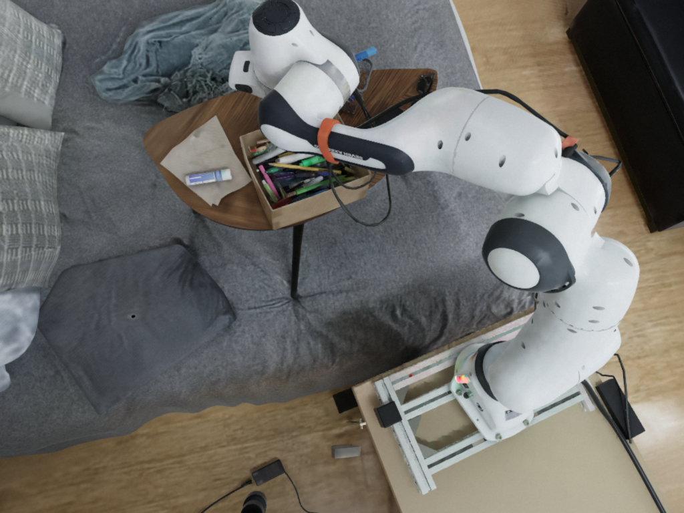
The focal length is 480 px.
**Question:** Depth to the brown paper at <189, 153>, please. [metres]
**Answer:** 1.1 meters

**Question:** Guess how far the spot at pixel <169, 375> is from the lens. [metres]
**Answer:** 1.5 meters

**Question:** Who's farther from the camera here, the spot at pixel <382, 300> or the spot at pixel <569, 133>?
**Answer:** the spot at pixel <569, 133>

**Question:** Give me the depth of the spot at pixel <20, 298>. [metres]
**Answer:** 1.3 meters

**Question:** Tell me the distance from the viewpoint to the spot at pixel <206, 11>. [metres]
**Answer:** 1.7 meters

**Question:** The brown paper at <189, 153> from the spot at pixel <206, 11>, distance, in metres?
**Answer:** 0.8 meters

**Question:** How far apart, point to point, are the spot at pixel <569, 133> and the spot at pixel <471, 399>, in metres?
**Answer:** 1.7 meters

